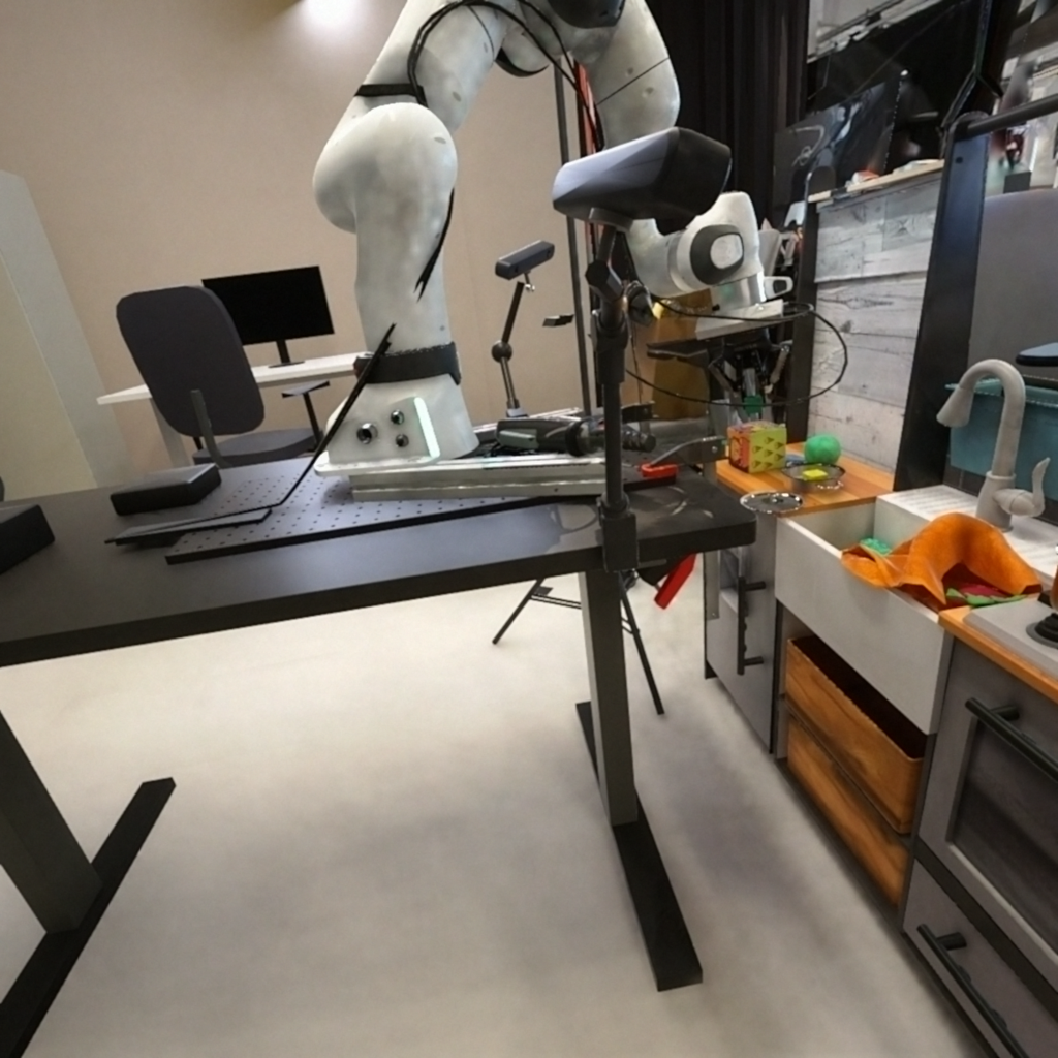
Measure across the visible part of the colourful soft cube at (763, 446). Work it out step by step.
Real size: about 10.0 cm
Edge pixels: (758, 420), (768, 470)
Size in the image = sqrt((768 - 758)^2 + (470 - 420)^2) = 51 px
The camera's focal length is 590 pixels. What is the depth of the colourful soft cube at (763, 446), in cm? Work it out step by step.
Distance = focal length * real size / size in the image = 590 * 10.0 / 51 = 115.7 cm
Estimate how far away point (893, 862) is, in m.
0.833
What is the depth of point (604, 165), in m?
0.324
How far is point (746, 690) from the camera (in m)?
1.224
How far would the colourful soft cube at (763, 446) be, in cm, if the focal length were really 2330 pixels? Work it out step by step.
Distance = focal length * real size / size in the image = 2330 * 10.0 / 51 = 456.9 cm
